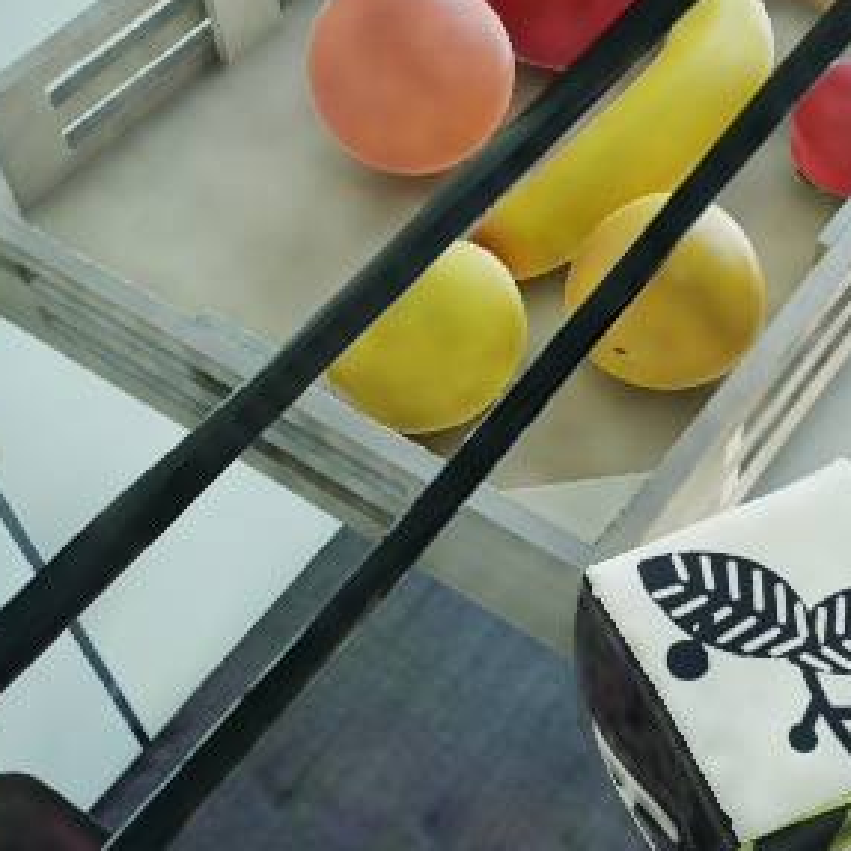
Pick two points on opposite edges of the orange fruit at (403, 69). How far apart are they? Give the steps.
Real size ~ 7.0 cm
Edge pixels: (307, 69), (514, 69)
Size in the image = 514 - 307 = 207 px
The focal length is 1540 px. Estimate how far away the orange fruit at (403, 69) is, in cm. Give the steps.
Depth = focal length * real size / size in the image = 1540 * 7.0 / 207 = 52.1 cm
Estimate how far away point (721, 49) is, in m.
0.55
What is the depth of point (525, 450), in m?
0.49
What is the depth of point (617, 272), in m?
0.18
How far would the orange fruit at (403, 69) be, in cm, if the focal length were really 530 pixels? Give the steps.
Depth = focal length * real size / size in the image = 530 * 7.0 / 207 = 17.9 cm
